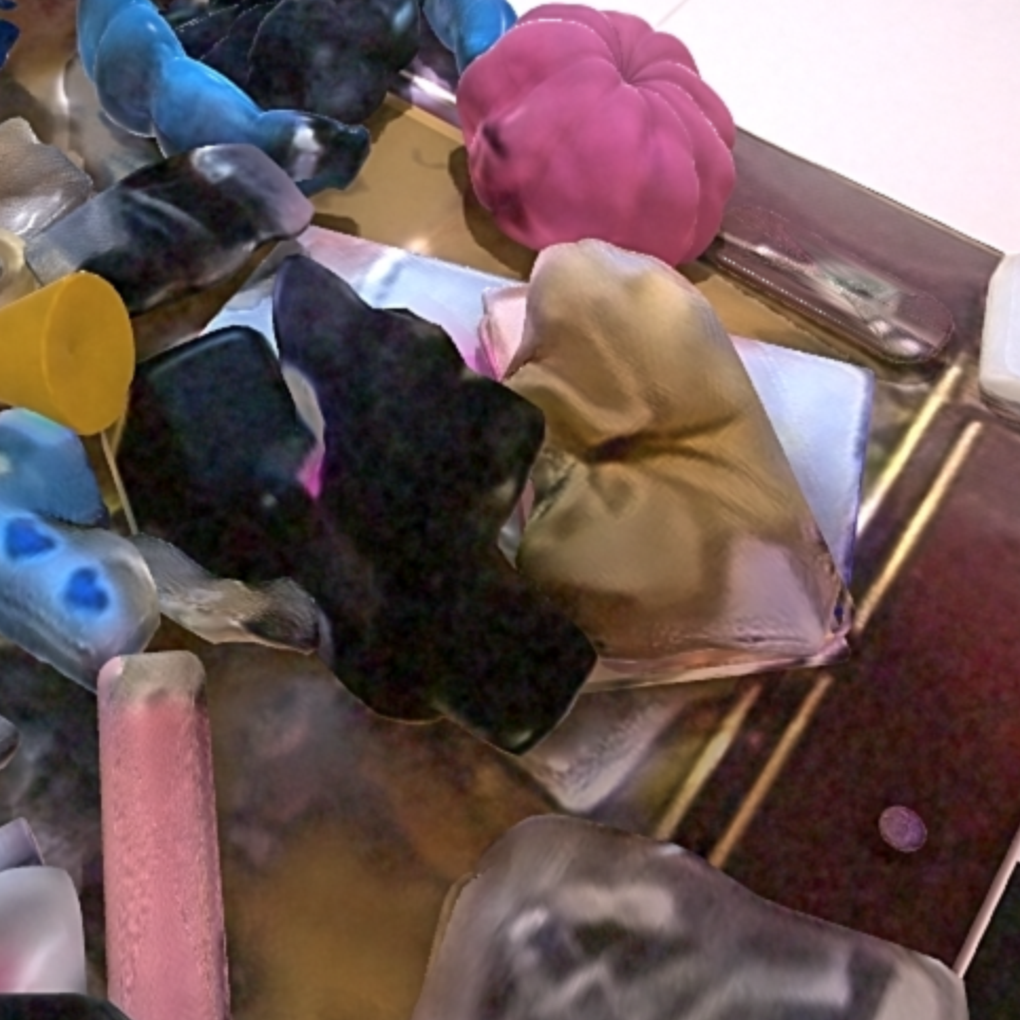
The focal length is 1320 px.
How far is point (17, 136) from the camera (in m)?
0.474
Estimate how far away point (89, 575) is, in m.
0.335
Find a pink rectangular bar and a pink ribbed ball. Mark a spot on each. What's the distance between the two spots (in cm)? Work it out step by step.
Pink rectangular bar: at (153, 765), depth ≈ 31.4 cm
Pink ribbed ball: at (628, 104), depth ≈ 45.3 cm
Difference in the image plane ≈ 23.8 cm
Depth difference = 45.3 - 31.4 = 13.9 cm
Total distance = sqrt(difference in the image plane^2 + depth difference^2) = sqrt(23.8^2 + 13.9^2) = 27.6 cm
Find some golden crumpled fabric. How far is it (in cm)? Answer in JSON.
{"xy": [702, 529], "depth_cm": 35.5}
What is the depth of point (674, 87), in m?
0.469
